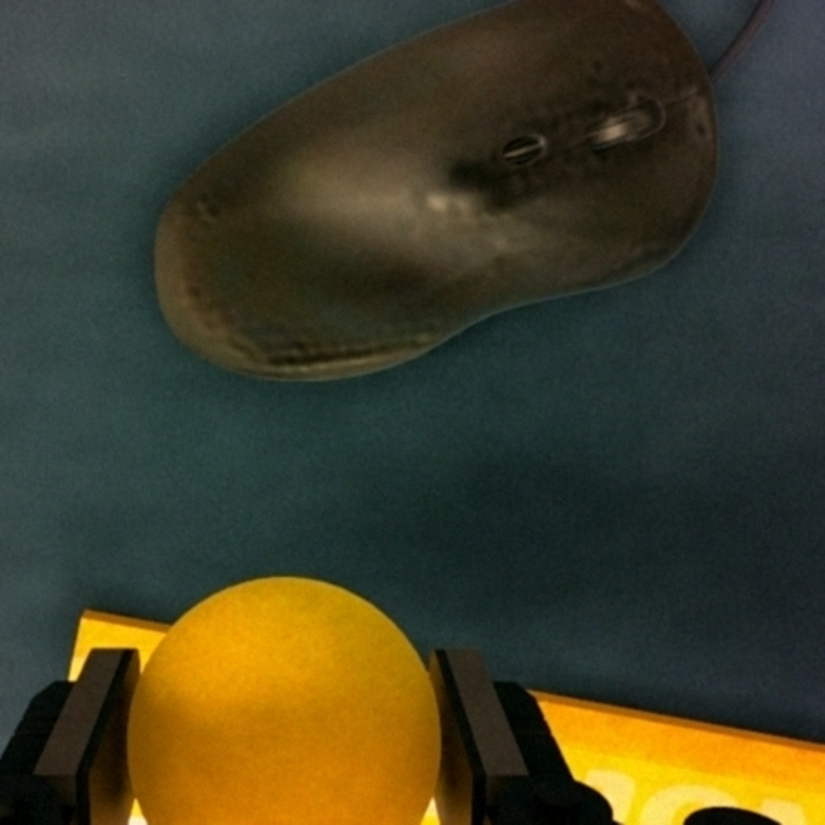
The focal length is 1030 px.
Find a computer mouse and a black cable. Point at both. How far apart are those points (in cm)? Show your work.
Computer mouse: at (351, 188), depth ≈ 18.7 cm
Black cable: at (749, 35), depth ≈ 20.9 cm
Gap across the image ≈ 9.0 cm
Depth gap = 20.9 - 18.7 = 2.2 cm
Straight-line distance = sqrt(gap across the image^2 + depth gap^2) = sqrt(9.0^2 + 2.2^2) = 9.3 cm
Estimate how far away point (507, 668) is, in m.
0.245
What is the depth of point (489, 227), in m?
0.184
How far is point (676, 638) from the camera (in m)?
0.244
